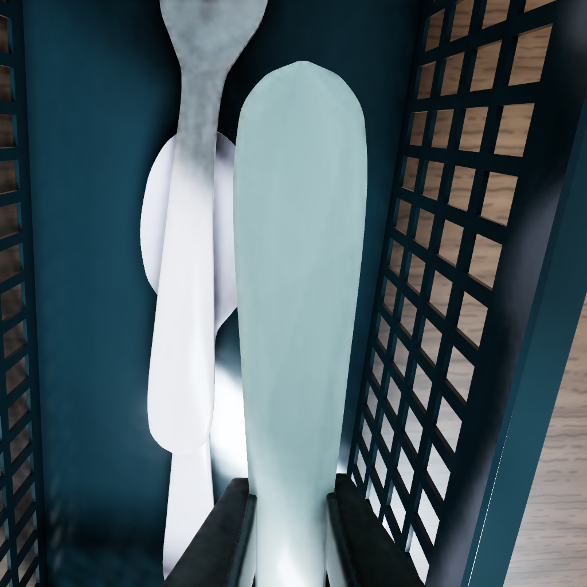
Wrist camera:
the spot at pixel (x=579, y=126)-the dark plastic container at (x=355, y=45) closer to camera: spot at pixel (x=579, y=126)
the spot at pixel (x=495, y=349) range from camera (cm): 9.4
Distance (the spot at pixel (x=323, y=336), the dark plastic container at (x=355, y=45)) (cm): 9.5
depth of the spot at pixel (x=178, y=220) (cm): 13.5
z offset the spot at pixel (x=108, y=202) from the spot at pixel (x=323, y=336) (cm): 7.4
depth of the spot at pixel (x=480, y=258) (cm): 16.3
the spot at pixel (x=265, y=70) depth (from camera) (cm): 14.3
